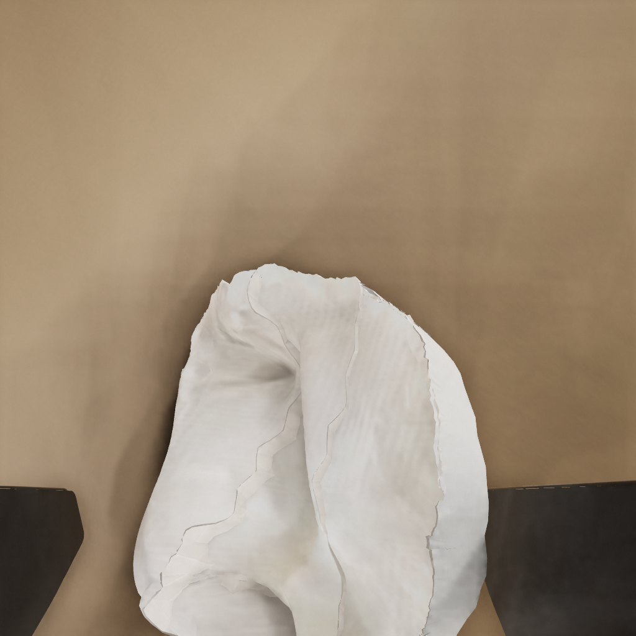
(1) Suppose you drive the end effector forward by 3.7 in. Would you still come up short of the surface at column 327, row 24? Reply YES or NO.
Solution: NO
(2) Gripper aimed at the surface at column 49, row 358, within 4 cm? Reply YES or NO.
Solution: NO
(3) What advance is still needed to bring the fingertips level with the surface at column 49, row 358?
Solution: 2.4 cm
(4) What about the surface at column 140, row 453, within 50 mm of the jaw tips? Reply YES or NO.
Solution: YES
